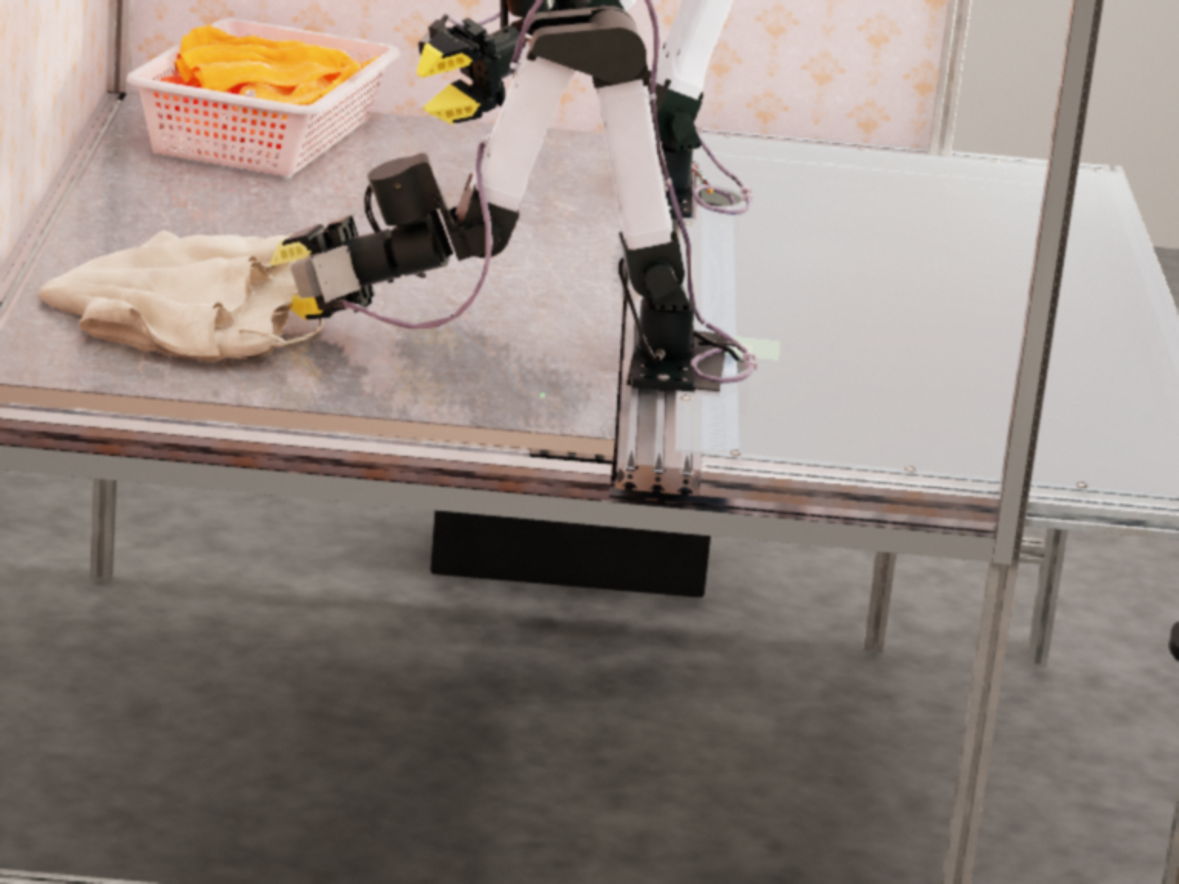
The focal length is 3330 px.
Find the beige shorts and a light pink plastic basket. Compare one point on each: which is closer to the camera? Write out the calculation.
Beige shorts: at (177, 286), depth ≈ 378.0 cm
Light pink plastic basket: at (356, 109), depth ≈ 448.0 cm
Depths: 378.0 < 448.0
Closer: beige shorts
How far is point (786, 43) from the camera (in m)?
4.640
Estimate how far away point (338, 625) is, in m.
4.882
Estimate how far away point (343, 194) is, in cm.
426.5
